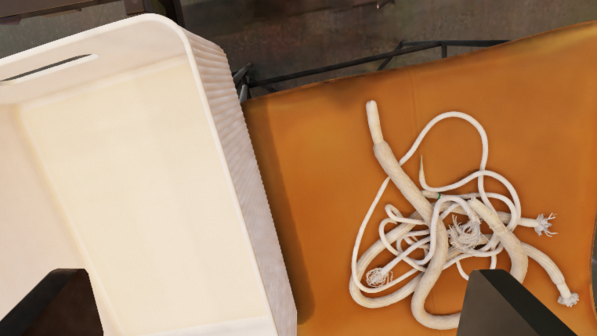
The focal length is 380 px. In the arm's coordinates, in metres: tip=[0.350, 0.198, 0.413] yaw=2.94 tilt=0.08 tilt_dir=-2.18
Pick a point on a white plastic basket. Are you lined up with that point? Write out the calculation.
White plastic basket: at (164, 256)
Where the gripper would land: (268, 129)
Gap right in the image ≈ -0.139 m
Gap up in the image ≈ -0.169 m
Image right, in the arm's axes = (cos(yaw), sin(yaw)) = (cos(2.94), sin(2.94)) = (-0.980, 0.200)
Image up, in the arm's axes = (-sin(yaw), cos(yaw)) = (-0.200, -0.980)
Move = gap right × image right + gap up × image up = -0.139 × (-0.980, 0.200) + (-0.169) × (-0.200, -0.980) = (0.170, 0.138) m
New position = tip + move = (0.350, 0.198) + (0.170, 0.138) = (0.520, 0.336) m
Length of the move = √(0.170² + 0.138²) = 0.219 m
Lined up (within 0.02 m)? 0.219 ≥ 0.02, so no
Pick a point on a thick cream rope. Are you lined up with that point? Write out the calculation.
Thick cream rope: at (396, 175)
Where the gripper would land: (268, 129)
Gap right in the image ≈ 0.160 m
Gap up in the image ≈ -0.057 m
Image right, in the arm's axes = (cos(yaw), sin(yaw)) = (cos(2.94), sin(2.94)) = (-0.980, 0.200)
Image up, in the arm's axes = (-sin(yaw), cos(yaw)) = (-0.200, -0.980)
Move = gap right × image right + gap up × image up = 0.160 × (-0.980, 0.200) + (-0.057) × (-0.200, -0.980) = (-0.145, 0.088) m
New position = tip + move = (0.350, 0.198) + (-0.145, 0.088) = (0.205, 0.286) m
Length of the move = √((-0.145)² + 0.088²) = 0.170 m
Lined up (within 0.02 m)? 0.170 ≥ 0.02, so no
